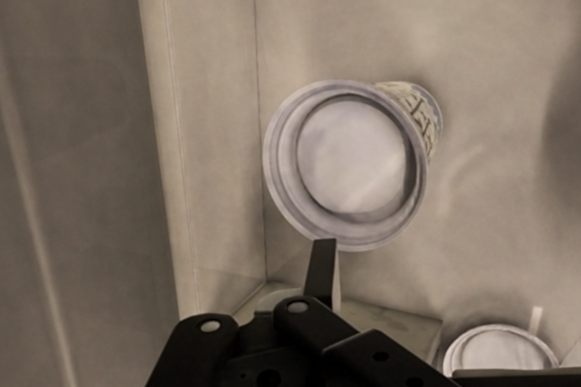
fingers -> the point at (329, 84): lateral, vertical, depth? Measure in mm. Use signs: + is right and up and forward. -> -47, +35, +116
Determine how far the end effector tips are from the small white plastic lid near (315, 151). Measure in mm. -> 146
